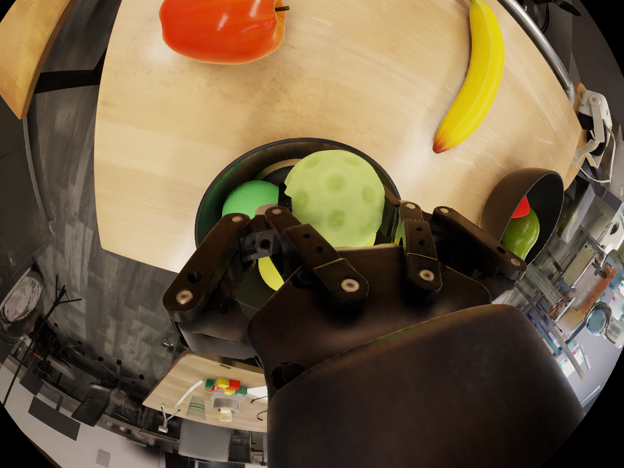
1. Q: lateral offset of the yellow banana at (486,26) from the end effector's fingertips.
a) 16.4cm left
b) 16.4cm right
b)
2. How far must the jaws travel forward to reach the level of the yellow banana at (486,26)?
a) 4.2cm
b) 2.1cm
a)
